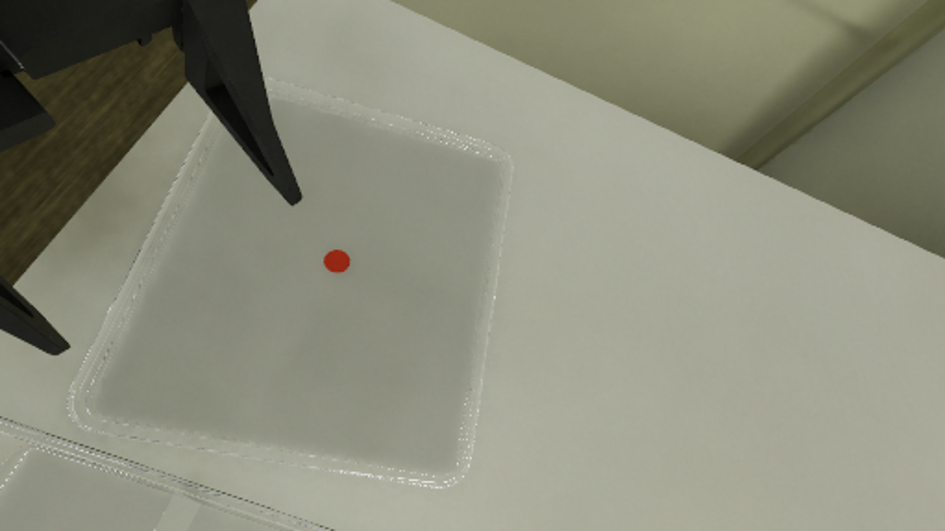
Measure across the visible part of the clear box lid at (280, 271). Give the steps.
True size ≈ 25.4 cm
Endpoints: (140, 248), (493, 307)
Size in the image = sqrt((493 - 140)^2 + (307 - 248)^2) = 358 px
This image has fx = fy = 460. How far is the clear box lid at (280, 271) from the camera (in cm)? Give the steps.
Distance from the camera = focal length * true size / size in the image = 460 * 25.4 / 358 = 32.6 cm
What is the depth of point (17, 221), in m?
1.004
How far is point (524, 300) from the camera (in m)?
0.382
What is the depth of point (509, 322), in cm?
37.1
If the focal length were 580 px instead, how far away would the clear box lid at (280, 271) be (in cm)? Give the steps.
Distance from the camera = focal length * true size / size in the image = 580 * 25.4 / 358 = 41.2 cm
